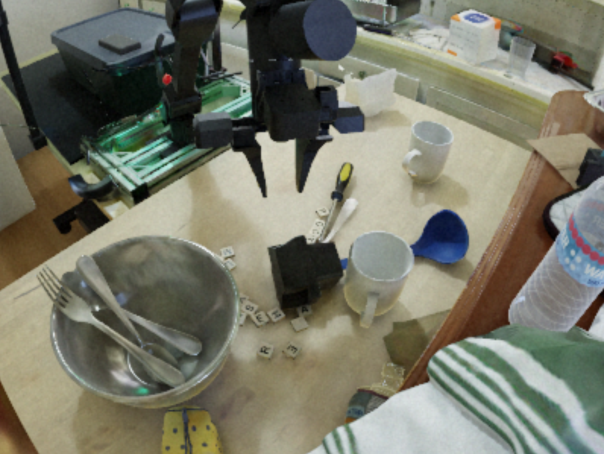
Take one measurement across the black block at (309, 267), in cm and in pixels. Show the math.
True span ≈ 9.3 cm
Endpoints: (303, 235), (316, 302)
Span in the image = sqrt((316 - 303)^2 + (302 - 235)^2) = 68 px
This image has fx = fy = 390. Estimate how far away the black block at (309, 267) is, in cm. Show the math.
Distance from the camera = focal length * true span / span in the image = 390 * 9.3 / 68 = 53.3 cm
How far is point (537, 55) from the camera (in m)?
1.279
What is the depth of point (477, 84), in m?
1.186
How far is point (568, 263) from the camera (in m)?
0.229
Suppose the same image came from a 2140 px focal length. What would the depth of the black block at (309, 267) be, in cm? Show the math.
Distance from the camera = focal length * true span / span in the image = 2140 * 9.3 / 68 = 292.7 cm
